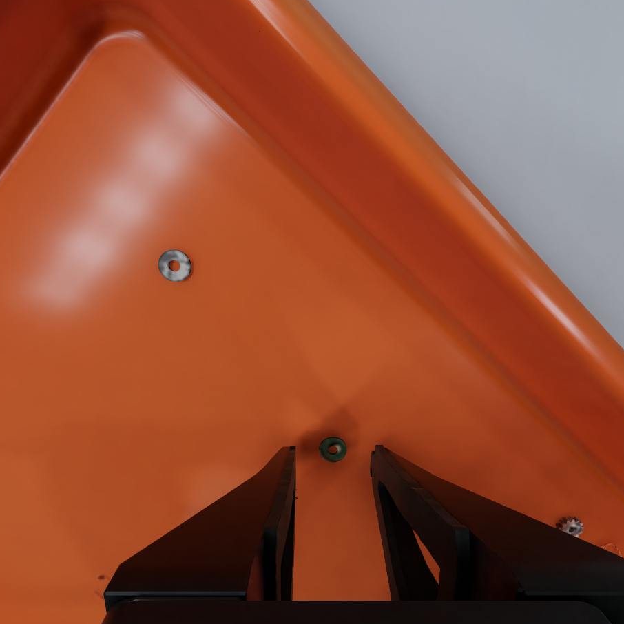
- The green washer at 340,446 or pixel 305,151, farther from camera?
- The green washer at 340,446.
- Could you check which is nearer to the camera, pixel 429,388 or pixel 454,583?
- Pixel 454,583.
- From the camera's point of view, which is nearer: pixel 389,401 or pixel 237,131?
- Pixel 237,131.
- From this vantage point, how far off is pixel 76,338 in cm?
- 12.3 cm.
- Say the depth of pixel 260,163. (Unit: cm)
- 11.2 cm.
